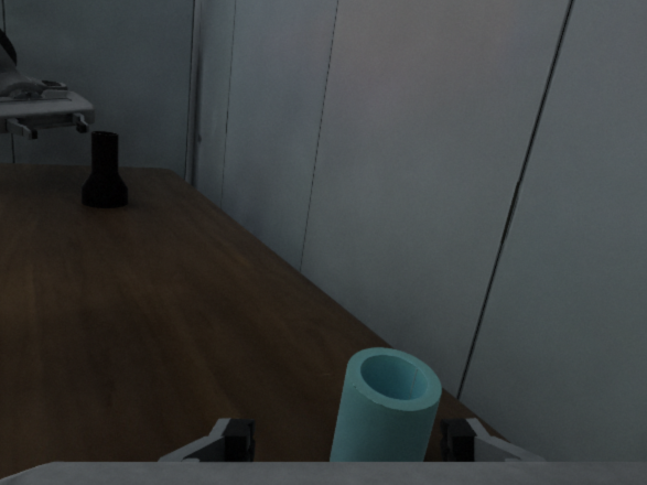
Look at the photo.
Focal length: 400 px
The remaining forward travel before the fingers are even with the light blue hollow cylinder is 7.1 centimetres.
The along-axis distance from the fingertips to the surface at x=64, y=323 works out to 22.8 centimetres.
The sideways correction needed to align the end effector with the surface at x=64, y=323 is 27.2 centimetres left.
